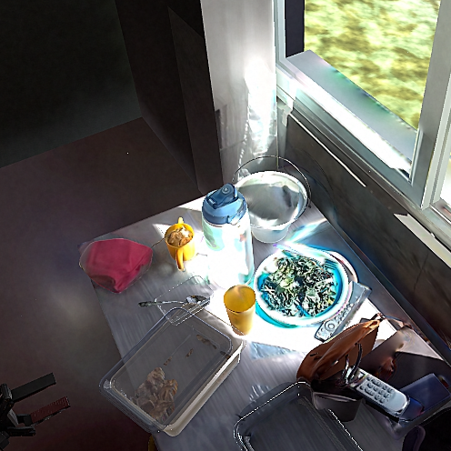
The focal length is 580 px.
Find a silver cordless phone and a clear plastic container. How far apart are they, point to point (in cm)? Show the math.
Silver cordless phone: pixel (387, 395), depth: about 112.3 cm
Clear plastic container: pixel (188, 364), depth: about 122.1 cm
Offset across the image: about 40.5 cm
Depth offset = 122.1 - 112.3 = 9.8 cm
Straight-line distance = sqrt(offset across the image^2 + depth offset^2) = sqrt(40.5^2 + 9.8^2) = 41.7 cm
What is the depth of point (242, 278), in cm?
144.1
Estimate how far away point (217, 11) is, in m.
1.495
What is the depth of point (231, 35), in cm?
151.2
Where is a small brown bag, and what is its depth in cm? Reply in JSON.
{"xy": [348, 344], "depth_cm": 117.9}
